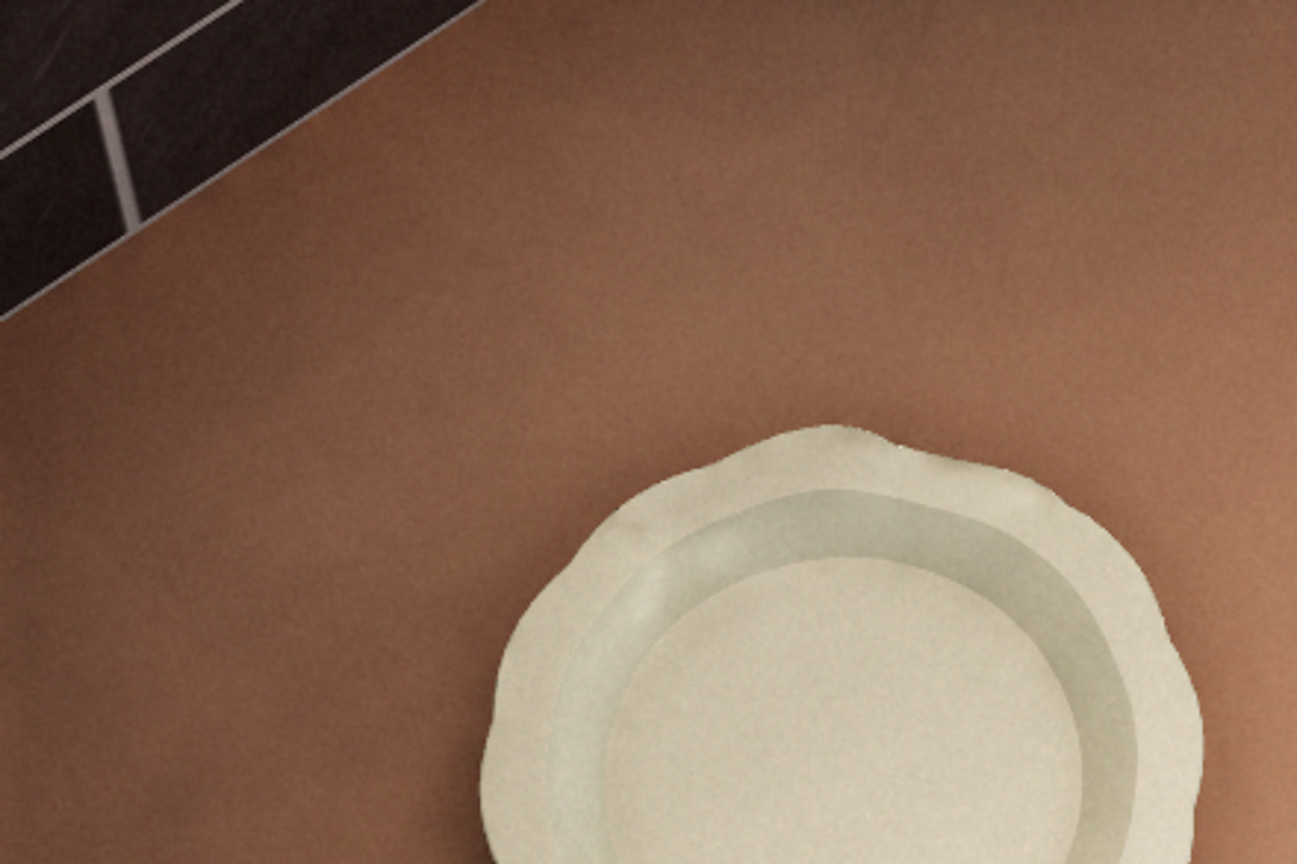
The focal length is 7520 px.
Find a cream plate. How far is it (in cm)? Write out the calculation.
Position in the image: (850, 662)
Endpoints: (487, 743), (1201, 743)
Span in the image = 1201 - 487 = 714 px
Actual span ≈ 9.5 cm
Distance from the camera = focal length × actual span / span in the image = 7520 × 9.5 / 714 = 100.1 cm
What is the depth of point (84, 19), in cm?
99.7
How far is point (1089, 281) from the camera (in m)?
1.06
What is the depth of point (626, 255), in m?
1.06
